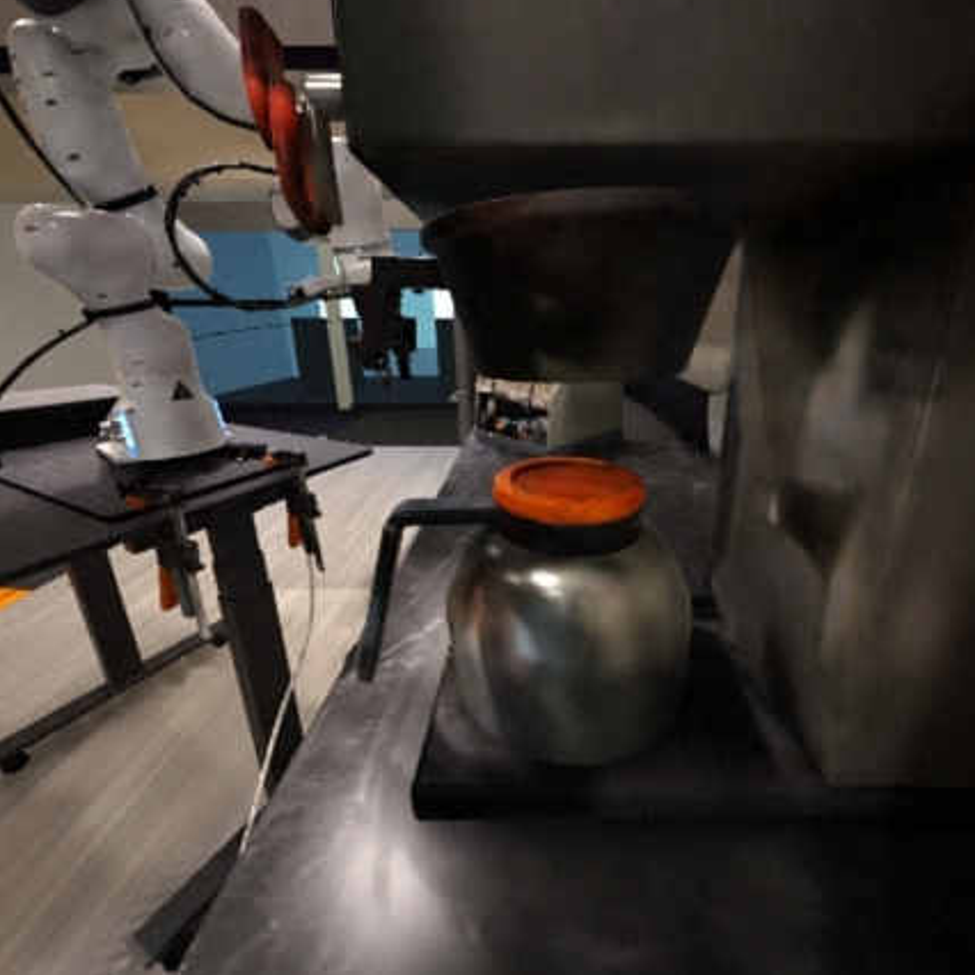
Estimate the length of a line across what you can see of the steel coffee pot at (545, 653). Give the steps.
True size ~ 19.4 cm
Edges: (373, 575), (691, 632)
Size in pixels = sqrt((691 - 373)**2 + (632 - 575)**2) = 323 px
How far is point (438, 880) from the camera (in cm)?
23.3
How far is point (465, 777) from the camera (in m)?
0.258
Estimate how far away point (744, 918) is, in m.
0.217
